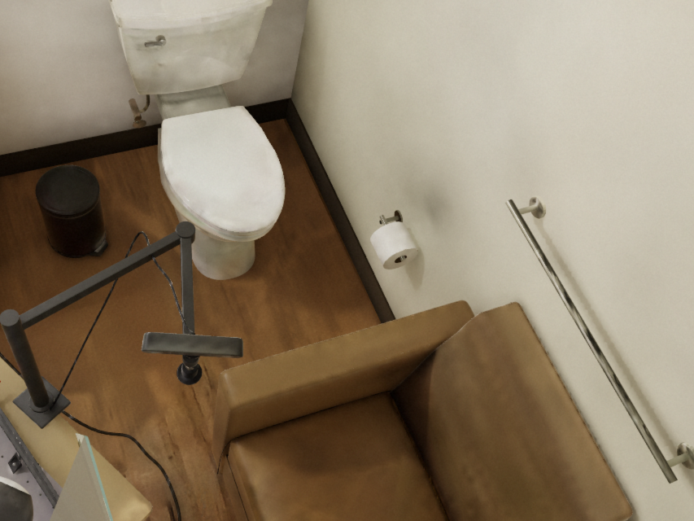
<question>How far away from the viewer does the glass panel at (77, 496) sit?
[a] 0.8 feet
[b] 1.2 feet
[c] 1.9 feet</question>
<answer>[c]</answer>
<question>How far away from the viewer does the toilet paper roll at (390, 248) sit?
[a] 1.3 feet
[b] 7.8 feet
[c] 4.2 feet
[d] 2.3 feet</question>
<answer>[b]</answer>
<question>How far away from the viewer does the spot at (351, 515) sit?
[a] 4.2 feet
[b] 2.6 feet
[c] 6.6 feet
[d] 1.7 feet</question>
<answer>[c]</answer>
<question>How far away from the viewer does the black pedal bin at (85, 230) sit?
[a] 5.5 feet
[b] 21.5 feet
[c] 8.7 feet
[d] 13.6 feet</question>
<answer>[c]</answer>
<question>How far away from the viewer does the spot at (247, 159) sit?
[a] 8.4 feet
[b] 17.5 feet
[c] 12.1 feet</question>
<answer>[a]</answer>
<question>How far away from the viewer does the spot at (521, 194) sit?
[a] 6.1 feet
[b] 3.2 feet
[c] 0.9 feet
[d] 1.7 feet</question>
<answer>[a]</answer>
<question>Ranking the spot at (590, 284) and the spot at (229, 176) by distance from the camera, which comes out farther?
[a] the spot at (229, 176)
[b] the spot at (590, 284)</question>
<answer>[a]</answer>
